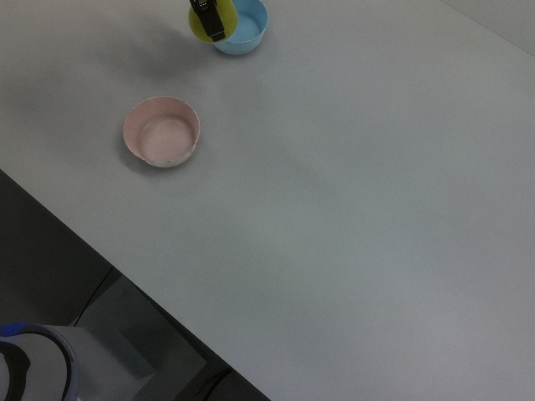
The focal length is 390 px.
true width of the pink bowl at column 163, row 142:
12.3 centimetres
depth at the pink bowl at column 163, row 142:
64.7 centimetres
